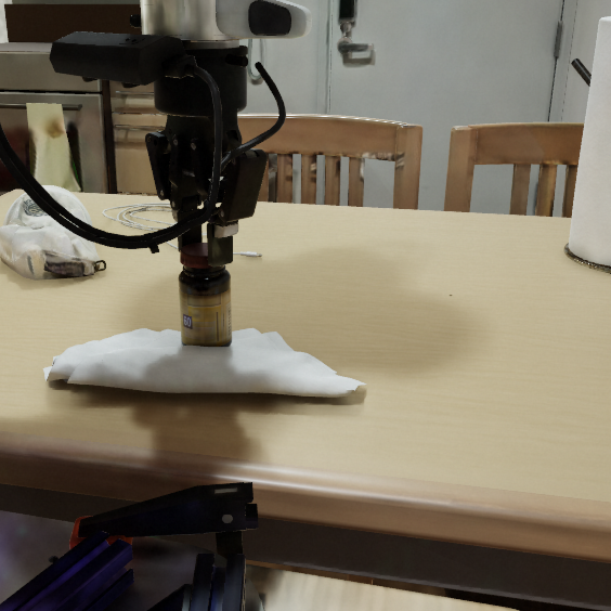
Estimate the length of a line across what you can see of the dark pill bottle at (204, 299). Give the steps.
Actual span ≈ 7.0 cm
Edges: (204, 268), (206, 346)
Apparent span = √((206 − 204)² + (346 − 268)²) = 78 px
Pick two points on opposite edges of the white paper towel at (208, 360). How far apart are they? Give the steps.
Actual span ≈ 22.4 cm
Edges: (53, 356), (323, 363)
Apparent span = √((323 − 53)² + (363 − 356)²) = 270 px
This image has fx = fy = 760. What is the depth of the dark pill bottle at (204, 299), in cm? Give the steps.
Depth = focal length × actual span ÷ apparent span = 760 × 7.0 ÷ 78 = 68.2 cm
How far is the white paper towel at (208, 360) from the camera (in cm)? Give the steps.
Depth = focal length × actual span ÷ apparent span = 760 × 22.4 ÷ 270 = 63.1 cm
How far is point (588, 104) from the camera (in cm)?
90.8
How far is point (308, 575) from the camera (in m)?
0.42
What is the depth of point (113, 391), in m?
0.63
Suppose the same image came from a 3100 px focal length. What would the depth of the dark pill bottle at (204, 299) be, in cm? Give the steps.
Depth = focal length × actual span ÷ apparent span = 3100 × 7.0 ÷ 78 = 278.2 cm
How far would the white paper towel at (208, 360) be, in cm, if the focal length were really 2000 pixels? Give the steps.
Depth = focal length × actual span ÷ apparent span = 2000 × 22.4 ÷ 270 = 165.9 cm
